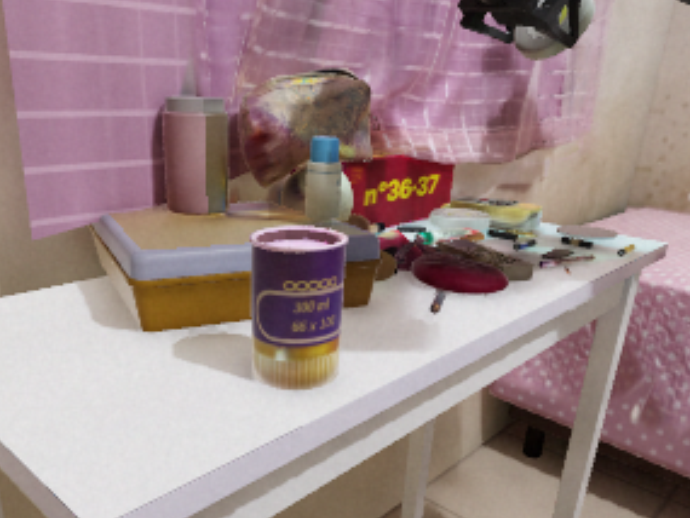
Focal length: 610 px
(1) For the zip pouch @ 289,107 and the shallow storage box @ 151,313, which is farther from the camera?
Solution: the zip pouch
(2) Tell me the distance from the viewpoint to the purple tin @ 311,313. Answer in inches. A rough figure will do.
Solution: 16 in
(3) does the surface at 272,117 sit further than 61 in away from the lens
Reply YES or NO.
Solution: NO
